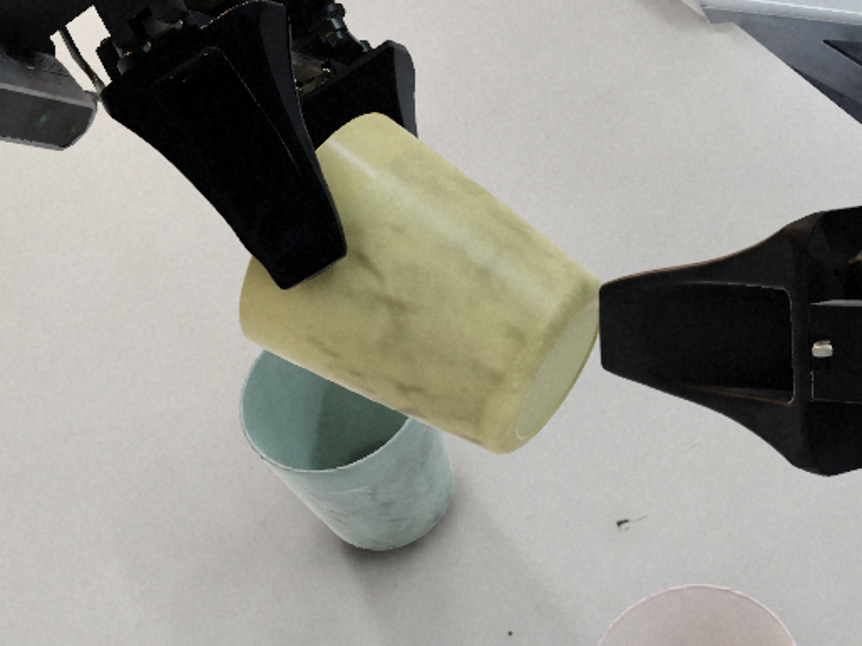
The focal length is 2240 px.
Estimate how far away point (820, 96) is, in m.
1.002
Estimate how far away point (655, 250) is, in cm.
97.6
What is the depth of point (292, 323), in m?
0.616
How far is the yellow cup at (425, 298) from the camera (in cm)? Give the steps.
Physical size ~ 6.6 cm
Edge pixels: (366, 396), (490, 193)
Size in pixels = sqrt((490 - 366)**2 + (396 - 193)**2) = 238 px
Depth = focal length * physical size / size in pixels = 2240 * 6.6 / 238 = 62.1 cm
